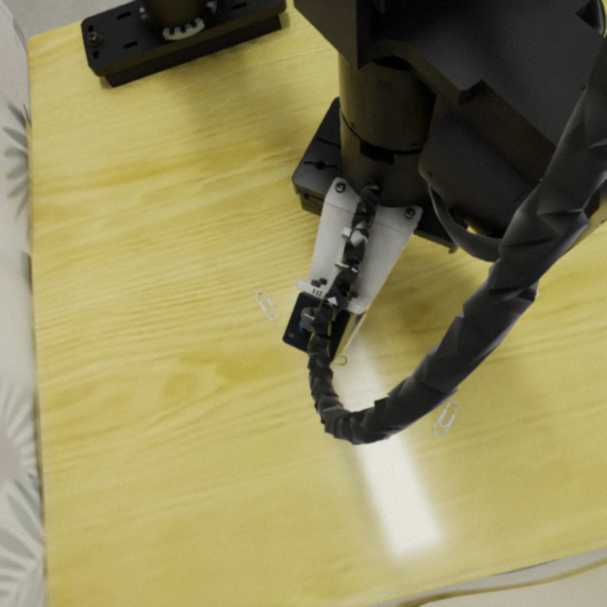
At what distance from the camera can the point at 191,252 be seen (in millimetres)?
432

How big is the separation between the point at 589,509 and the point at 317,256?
0.249 m

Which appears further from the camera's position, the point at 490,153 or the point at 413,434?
the point at 413,434

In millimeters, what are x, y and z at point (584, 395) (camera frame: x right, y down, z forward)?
(198, 65, 353)

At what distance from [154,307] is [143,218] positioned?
8.7cm

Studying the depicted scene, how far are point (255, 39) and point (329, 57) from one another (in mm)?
80

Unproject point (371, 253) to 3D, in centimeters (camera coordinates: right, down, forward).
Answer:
(3.6, -2.7, 26.8)

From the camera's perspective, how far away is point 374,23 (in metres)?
0.156

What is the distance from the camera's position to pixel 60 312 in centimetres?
43.0

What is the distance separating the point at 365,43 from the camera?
0.497ft

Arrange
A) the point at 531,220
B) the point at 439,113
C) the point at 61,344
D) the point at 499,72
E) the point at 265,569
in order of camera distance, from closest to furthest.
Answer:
the point at 531,220, the point at 499,72, the point at 439,113, the point at 265,569, the point at 61,344

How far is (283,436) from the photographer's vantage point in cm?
37.2

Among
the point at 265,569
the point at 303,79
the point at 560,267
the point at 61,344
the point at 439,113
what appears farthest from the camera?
the point at 303,79

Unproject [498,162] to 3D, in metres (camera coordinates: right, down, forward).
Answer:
(0.063, -0.046, 0.162)

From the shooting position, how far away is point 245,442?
1.228 feet

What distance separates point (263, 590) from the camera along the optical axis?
0.341m

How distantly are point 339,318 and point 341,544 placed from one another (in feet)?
0.596

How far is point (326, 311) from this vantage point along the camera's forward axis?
9.18 inches

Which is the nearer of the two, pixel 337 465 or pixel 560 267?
pixel 337 465

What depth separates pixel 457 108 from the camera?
0.164 meters

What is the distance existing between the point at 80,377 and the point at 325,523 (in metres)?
0.227

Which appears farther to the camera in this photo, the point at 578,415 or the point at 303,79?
the point at 303,79

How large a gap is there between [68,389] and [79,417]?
2.6 centimetres
